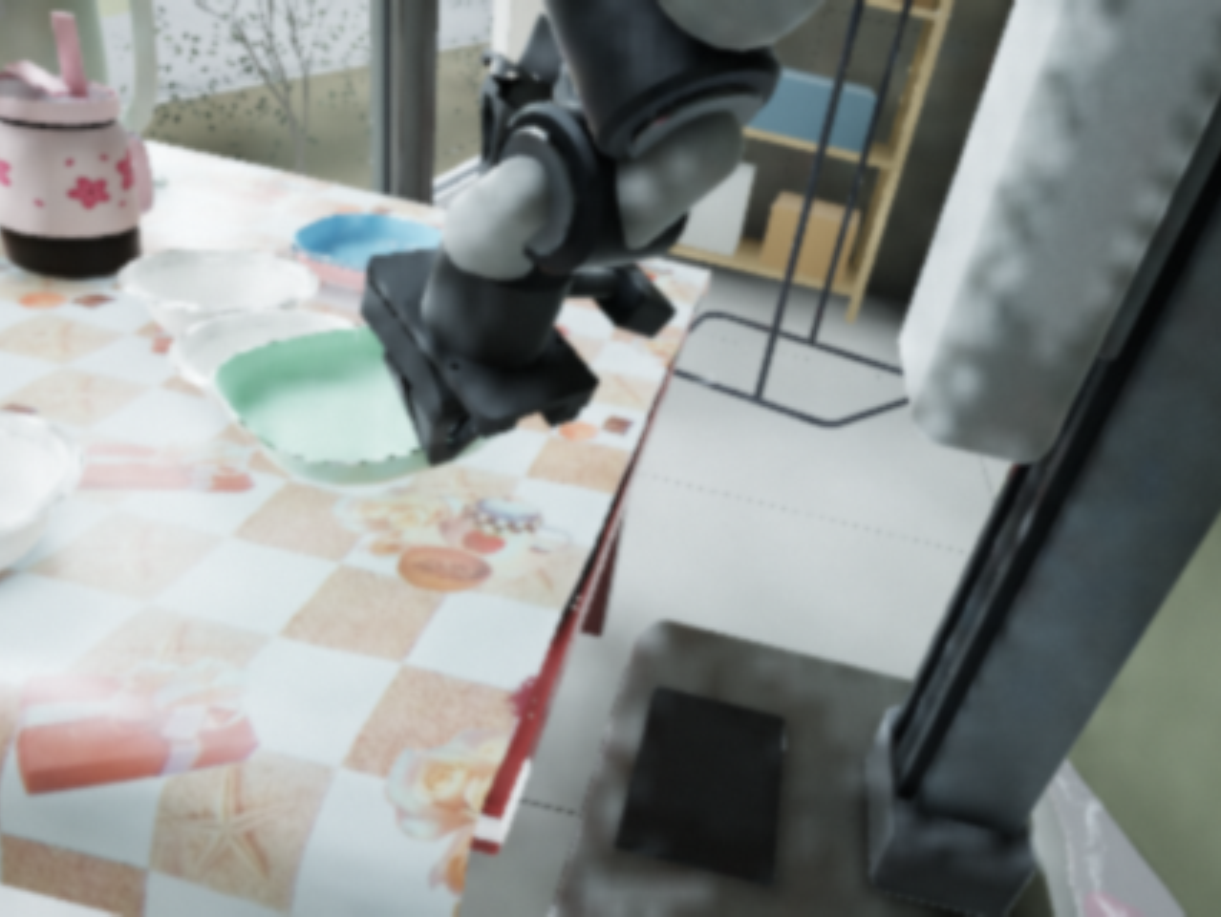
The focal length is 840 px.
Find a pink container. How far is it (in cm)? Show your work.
Pixel: (78, 181)
Opposite edges: (65, 123), (65, 280)
Apparent span = 280 - 123 = 157 px
Real span ~ 12.5 cm
Distance from the camera = focal length * real span / apparent span = 840 * 12.5 / 157 = 66.9 cm
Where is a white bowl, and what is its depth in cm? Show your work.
Pixel: (233, 279)
Opposite edges: (141, 300), (297, 263)
Apparent span = sqrt((297 - 141)**2 + (300 - 263)**2) = 160 px
Real span ~ 13.2 cm
Distance from the camera = focal length * real span / apparent span = 840 * 13.2 / 160 = 69.3 cm
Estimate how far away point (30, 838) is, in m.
0.366
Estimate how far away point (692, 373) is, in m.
2.064
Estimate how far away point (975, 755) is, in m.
0.715
